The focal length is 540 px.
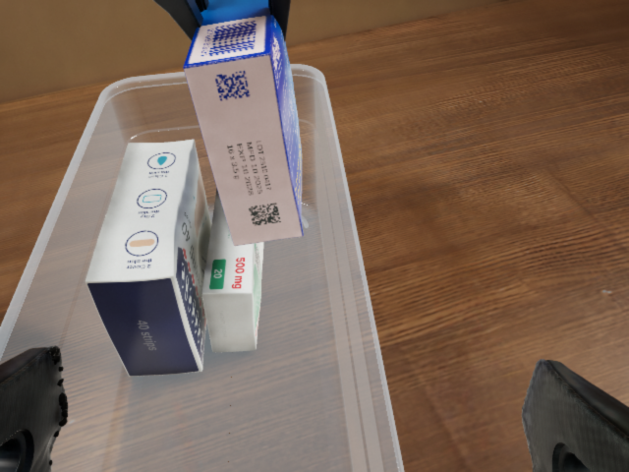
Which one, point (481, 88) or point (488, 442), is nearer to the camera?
point (488, 442)

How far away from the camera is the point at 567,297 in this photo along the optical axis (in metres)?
0.317

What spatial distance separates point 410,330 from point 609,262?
138 mm

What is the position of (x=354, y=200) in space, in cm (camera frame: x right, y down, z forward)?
(2.9, -2.6, 38.9)

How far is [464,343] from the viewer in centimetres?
29.7

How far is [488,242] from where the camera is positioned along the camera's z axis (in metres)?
0.352

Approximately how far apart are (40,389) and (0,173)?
408 mm

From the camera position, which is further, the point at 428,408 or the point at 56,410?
the point at 428,408

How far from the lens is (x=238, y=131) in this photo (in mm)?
193

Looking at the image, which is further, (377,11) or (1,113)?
(377,11)

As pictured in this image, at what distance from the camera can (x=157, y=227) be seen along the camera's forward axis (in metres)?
0.256

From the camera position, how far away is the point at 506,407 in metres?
0.268

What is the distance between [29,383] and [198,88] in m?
0.121

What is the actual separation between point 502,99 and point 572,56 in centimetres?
11.7

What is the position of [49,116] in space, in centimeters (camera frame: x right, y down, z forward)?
(-24.2, -10.9, 49.4)

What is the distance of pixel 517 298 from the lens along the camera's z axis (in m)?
0.318

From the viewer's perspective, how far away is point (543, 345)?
29.3 centimetres
